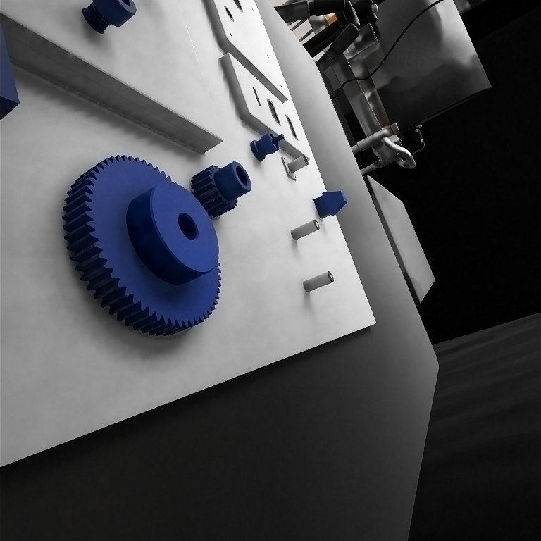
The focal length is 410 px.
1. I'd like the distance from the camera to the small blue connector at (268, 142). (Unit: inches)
10.8
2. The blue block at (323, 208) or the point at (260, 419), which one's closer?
point at (260, 419)
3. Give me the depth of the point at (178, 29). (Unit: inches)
8.3
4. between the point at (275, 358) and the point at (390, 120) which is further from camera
point at (390, 120)
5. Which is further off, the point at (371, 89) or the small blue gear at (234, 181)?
point at (371, 89)
